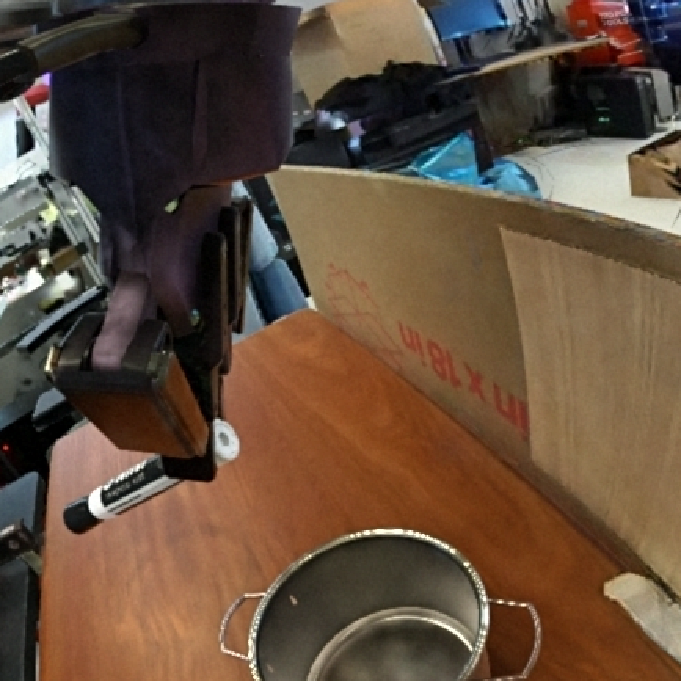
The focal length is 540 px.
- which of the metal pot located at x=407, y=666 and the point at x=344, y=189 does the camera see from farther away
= point at x=344, y=189
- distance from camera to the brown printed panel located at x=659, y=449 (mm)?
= 206
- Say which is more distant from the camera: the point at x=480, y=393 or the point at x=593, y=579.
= point at x=480, y=393
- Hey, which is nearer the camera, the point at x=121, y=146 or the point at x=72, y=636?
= point at x=121, y=146
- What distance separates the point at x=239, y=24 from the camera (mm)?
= 111
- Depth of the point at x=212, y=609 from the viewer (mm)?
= 291
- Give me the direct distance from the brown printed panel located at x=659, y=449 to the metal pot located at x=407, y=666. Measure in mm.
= 154
